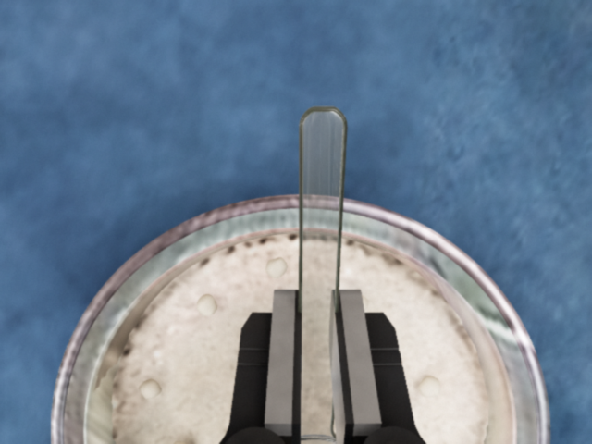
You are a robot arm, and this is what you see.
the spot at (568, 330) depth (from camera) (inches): 7.4
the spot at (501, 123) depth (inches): 7.1
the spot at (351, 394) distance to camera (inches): 4.1
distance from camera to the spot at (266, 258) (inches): 6.2
